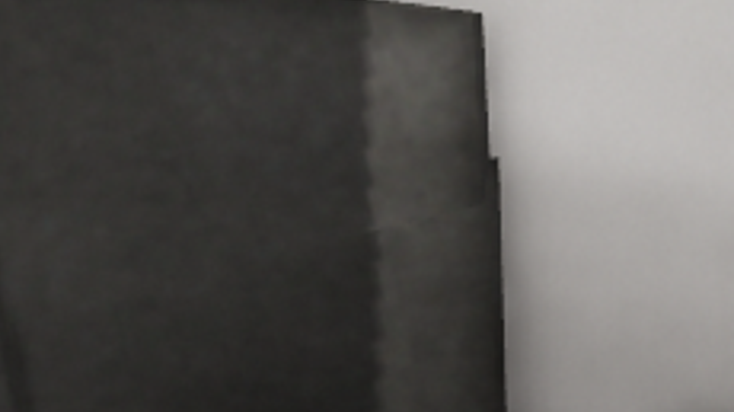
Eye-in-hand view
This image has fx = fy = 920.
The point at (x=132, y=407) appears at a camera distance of 0.117 m.
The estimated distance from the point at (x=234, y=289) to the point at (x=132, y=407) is 0.019 m.
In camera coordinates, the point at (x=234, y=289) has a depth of 0.115 m.
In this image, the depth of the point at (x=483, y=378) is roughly 0.110 m.
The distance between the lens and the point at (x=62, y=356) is 0.118 m.
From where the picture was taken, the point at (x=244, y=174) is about 0.116 m away.
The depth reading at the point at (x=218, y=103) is 0.117 m.
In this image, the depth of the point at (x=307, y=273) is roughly 0.114 m.
